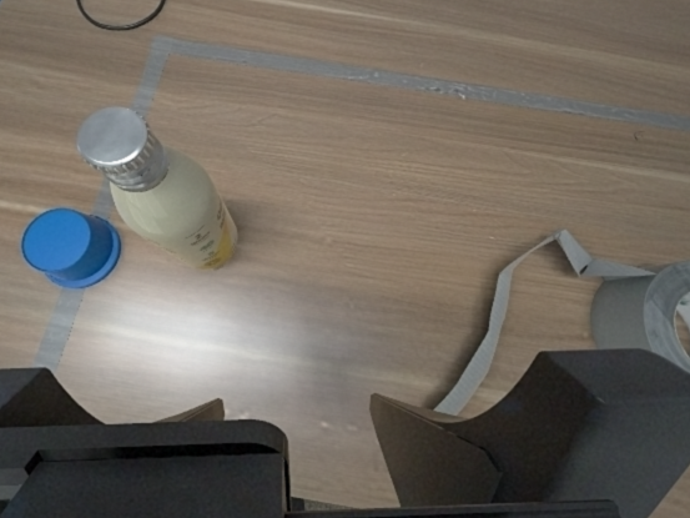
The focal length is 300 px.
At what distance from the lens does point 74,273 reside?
23.7 cm

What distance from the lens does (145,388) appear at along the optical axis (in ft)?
0.82

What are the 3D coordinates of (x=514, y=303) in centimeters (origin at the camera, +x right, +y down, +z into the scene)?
(16.8, 4.5, 35.0)

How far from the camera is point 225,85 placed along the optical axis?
1.087 feet

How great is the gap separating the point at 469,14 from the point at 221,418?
1.815 ft

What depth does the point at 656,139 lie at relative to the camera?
17.26 inches

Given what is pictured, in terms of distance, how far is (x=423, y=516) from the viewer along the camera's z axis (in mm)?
37

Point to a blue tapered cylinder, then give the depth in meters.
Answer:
(77, 252), 0.230 meters

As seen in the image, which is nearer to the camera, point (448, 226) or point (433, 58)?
point (448, 226)

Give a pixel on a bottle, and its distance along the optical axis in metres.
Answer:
(191,205), 0.168 metres

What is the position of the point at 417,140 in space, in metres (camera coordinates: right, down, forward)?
(0.078, -0.144, 0.369)

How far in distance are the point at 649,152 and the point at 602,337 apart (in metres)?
0.25

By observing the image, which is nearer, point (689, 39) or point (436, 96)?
point (436, 96)

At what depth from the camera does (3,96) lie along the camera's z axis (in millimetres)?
269

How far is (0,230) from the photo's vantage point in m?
0.24

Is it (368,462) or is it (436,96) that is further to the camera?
(436,96)

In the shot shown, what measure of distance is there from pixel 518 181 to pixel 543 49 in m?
0.21

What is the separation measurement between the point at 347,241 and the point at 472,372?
168mm

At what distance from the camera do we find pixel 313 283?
30.7cm
